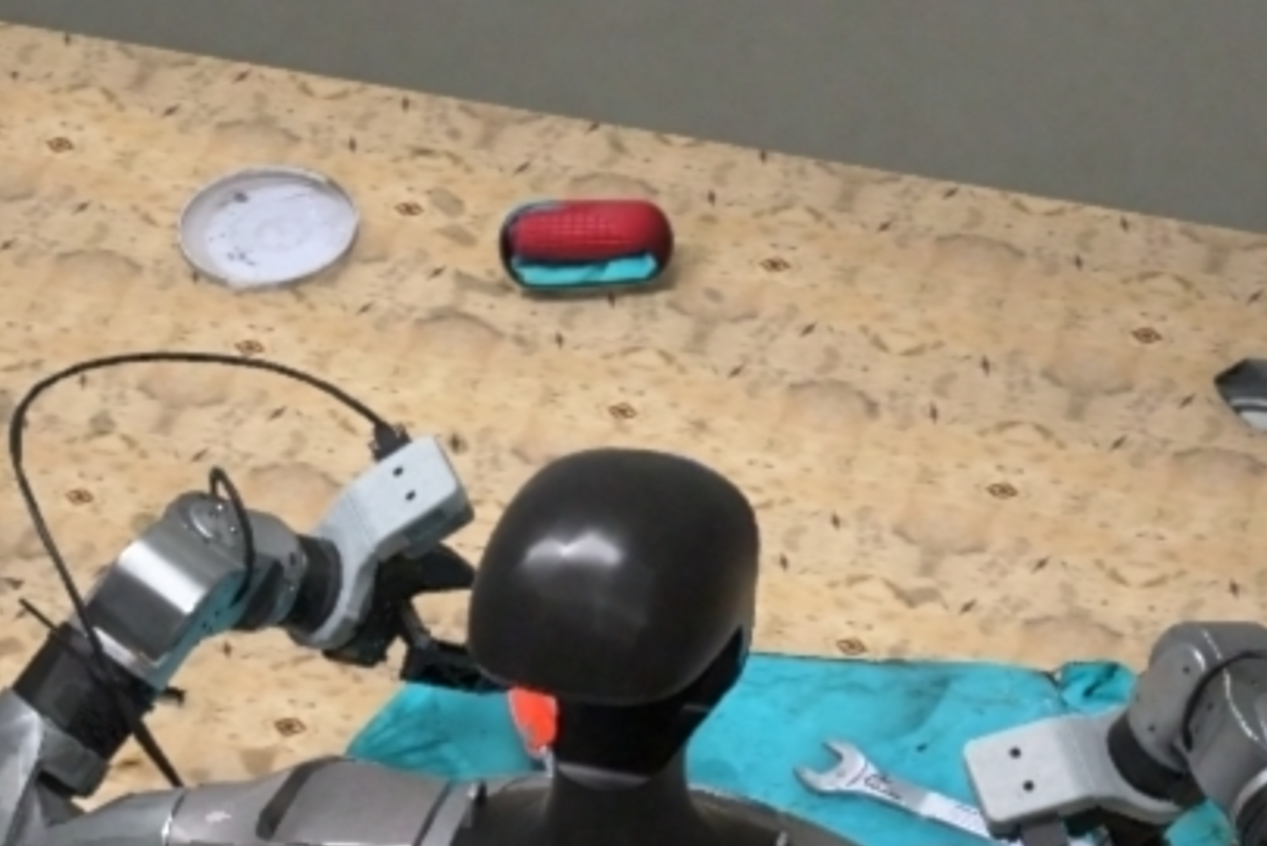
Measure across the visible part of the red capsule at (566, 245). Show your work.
True size ≈ 10.3 cm
Endpoints: (500, 245), (674, 245)
Size in the image = 674 − 500 = 174 px
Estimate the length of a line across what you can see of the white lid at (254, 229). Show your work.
True size ≈ 10.9 cm
Endpoints: (177, 229), (358, 229)
Size in the image = 358 − 177 = 181 px
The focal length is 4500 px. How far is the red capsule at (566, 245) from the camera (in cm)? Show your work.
Distance = focal length × true size / size in the image = 4500 × 10.3 / 174 = 266.4 cm
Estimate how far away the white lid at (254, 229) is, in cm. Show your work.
Distance = focal length × true size / size in the image = 4500 × 10.9 / 181 = 271.0 cm
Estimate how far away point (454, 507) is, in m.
2.218
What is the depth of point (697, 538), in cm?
188.9
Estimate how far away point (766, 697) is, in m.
2.457
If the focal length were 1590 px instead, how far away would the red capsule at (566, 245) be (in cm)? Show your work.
Distance = focal length × true size / size in the image = 1590 × 10.3 / 174 = 94.1 cm
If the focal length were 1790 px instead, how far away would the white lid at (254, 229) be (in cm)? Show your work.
Distance = focal length × true size / size in the image = 1790 × 10.9 / 181 = 107.8 cm
